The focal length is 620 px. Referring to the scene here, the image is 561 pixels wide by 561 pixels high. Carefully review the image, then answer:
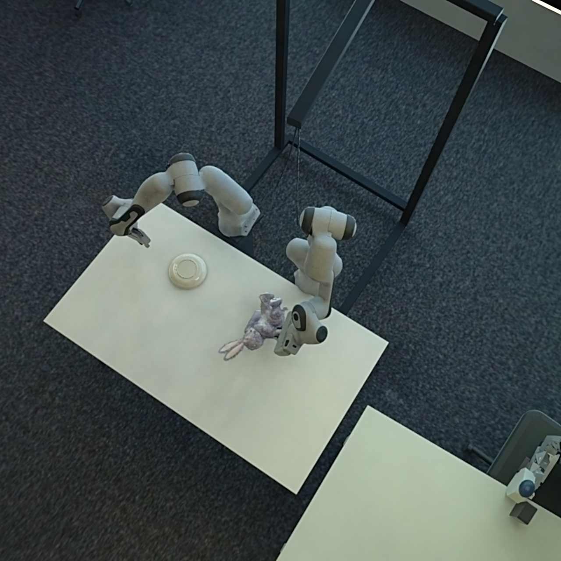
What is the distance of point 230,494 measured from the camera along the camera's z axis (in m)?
3.350

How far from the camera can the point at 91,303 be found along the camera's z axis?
9.616ft

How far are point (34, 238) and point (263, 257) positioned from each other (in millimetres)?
1435

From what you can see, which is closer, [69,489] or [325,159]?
[69,489]

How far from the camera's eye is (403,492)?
8.752 ft

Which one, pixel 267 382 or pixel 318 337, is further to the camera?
pixel 267 382

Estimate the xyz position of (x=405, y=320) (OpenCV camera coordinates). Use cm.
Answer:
(75.0, 23.8, 371.5)

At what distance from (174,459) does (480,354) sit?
1.860 metres

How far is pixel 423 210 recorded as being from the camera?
3.978 metres

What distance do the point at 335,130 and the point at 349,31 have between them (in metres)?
2.006

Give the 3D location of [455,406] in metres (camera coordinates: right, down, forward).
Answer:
(0.997, 0.719, 3.537)

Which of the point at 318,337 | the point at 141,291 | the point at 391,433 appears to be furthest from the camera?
the point at 141,291

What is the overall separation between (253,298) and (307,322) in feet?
1.700

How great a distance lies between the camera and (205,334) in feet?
9.471

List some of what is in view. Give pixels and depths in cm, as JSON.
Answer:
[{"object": "purple rabbit doll", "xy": [257, 335], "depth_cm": 273.2}, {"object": "white plate", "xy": [184, 278], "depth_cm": 294.7}]

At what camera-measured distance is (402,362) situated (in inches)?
142.66

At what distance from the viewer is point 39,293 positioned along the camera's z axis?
12.252 feet

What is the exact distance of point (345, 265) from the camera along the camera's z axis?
3.834 meters
